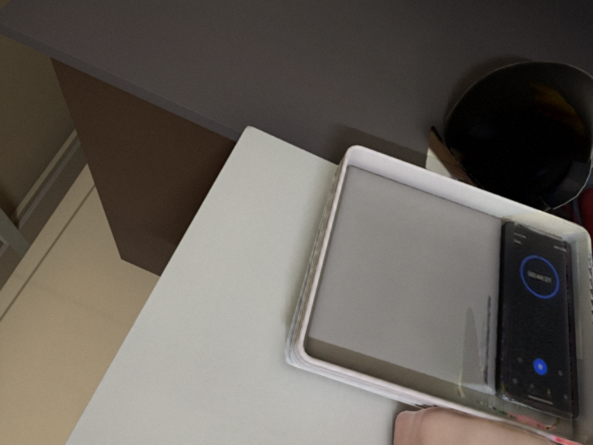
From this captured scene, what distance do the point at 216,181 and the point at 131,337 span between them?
7.21 inches

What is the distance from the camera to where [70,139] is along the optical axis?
1.257 meters

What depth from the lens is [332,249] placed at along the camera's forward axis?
0.418m

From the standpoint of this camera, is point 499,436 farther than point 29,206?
No

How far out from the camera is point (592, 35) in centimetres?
77.9

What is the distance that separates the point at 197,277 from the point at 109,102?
13.62 inches

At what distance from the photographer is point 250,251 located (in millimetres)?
464

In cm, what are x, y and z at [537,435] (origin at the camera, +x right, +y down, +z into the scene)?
(19.4, 17.1, 35.9)

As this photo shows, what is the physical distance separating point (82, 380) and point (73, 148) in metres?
0.636

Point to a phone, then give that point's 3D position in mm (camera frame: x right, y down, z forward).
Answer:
(544,258), at (254, 37, 458)

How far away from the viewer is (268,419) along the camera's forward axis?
0.400 meters

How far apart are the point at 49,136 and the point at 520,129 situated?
1.110 metres

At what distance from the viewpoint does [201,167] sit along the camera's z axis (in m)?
0.696

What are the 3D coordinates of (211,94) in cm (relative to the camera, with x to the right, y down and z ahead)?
(-10.3, -15.5, 54.2)

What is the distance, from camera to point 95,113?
677mm

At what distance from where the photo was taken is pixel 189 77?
0.546 meters

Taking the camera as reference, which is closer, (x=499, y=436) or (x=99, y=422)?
(x=499, y=436)

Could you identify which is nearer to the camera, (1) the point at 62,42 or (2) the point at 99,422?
(2) the point at 99,422
